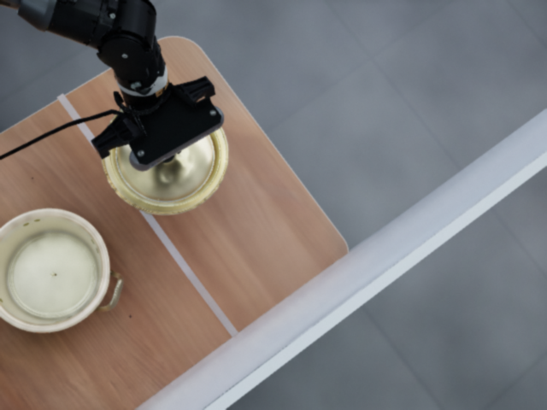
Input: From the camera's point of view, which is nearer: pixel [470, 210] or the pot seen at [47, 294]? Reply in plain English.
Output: Pixel [470, 210] is nearer the lens.
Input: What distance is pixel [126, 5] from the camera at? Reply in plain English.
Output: About 0.771 metres.
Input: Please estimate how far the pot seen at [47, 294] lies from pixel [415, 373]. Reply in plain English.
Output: My estimate is 1.101 metres.
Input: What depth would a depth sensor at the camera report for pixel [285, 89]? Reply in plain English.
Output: 1.974 metres from the camera.
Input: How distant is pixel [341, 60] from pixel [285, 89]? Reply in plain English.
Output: approx 0.181 metres
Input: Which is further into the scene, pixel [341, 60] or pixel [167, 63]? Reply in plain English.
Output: Pixel [341, 60], it's more distant.
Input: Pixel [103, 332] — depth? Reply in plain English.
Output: Roughly 1.057 metres from the viewpoint.
